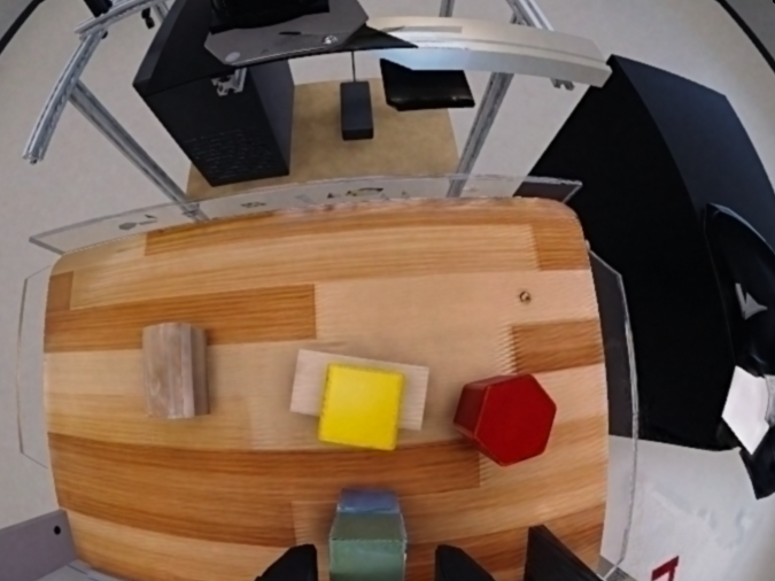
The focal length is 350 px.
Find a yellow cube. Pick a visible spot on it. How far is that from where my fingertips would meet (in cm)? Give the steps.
Where the fingertips would meet: pixel (375, 567), depth ≈ 13.0 cm
Yellow cube: pixel (354, 404), depth ≈ 12.6 cm
Forward = object depth - fingertip depth = 12.6 - 13.0 = -0.4 cm
Right of the fingertips ≈ -0.8 cm
Down from the fingertips ≈ -7.8 cm
Straight-line distance = sqrt(forward^2 + right^2 + down^2) = sqrt((-0.4)^2 + (-0.8)^2 + (-7.8)^2) = 7.9 cm
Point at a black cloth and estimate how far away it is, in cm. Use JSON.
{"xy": [769, 345], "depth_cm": 18.9}
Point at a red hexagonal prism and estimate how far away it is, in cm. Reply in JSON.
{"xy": [498, 410], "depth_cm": 14.2}
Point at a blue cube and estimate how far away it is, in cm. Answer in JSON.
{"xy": [385, 503], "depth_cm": 15.4}
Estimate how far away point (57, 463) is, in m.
0.174
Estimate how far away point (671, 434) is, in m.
0.293
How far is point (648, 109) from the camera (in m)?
0.249
